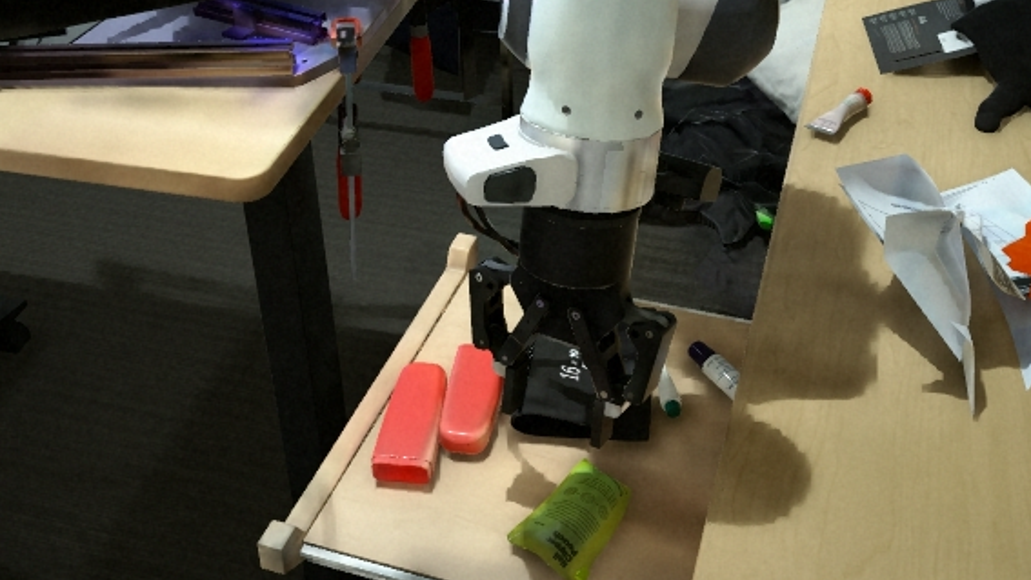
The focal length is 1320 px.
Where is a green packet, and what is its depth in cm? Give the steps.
Pixel: (564, 542)
Opposite edges: (547, 499), (607, 542)
Span in pixels = sqrt((607 - 547)^2 + (542 - 499)^2) = 74 px
True span: about 5.0 cm
Distance from the camera = focal length * true span / span in pixels = 1320 * 5.0 / 74 = 89.2 cm
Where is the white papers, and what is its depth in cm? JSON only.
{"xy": [911, 217], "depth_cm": 88.6}
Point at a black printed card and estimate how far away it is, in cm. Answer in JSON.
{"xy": [888, 44], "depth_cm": 132.6}
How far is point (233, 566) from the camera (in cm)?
178.0
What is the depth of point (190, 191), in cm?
108.8
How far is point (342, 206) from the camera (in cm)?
133.7
